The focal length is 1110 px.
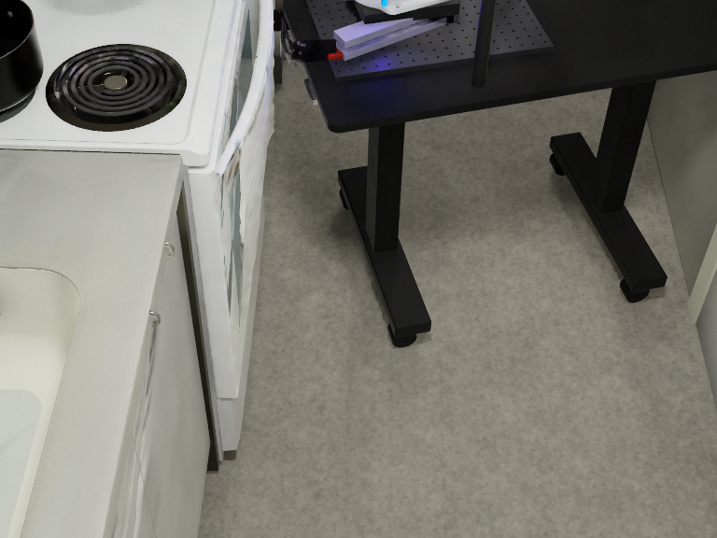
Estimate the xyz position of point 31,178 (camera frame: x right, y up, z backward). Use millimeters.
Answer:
(-509, 140, -1737)

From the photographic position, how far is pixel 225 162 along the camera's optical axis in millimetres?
1860

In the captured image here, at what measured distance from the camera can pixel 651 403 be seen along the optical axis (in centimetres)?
259.8

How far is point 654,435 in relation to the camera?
2.54 m

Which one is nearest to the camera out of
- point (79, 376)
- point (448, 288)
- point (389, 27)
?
point (79, 376)

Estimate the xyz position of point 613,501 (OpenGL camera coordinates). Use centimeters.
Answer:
(55.7, -50.6, -241.9)

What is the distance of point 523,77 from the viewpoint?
7.232ft

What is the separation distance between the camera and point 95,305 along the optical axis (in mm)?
1564

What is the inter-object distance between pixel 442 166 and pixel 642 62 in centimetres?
97.2

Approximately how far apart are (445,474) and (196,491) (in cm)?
58.2

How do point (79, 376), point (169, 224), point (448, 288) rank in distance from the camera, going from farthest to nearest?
point (448, 288) → point (169, 224) → point (79, 376)

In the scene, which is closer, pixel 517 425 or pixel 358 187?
pixel 517 425

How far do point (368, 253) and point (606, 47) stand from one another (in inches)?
31.77

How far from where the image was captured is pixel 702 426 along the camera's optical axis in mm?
2558

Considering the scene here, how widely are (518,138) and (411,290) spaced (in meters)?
0.78

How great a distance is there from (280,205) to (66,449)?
1.68m

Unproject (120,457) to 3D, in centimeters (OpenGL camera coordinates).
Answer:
(-29.9, -23.7, -140.5)

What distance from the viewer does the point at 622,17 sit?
234.8 cm

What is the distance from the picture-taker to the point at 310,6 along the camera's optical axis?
2.34m

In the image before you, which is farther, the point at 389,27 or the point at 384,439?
the point at 384,439

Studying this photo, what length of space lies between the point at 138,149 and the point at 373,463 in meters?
1.00

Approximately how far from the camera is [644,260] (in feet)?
9.08
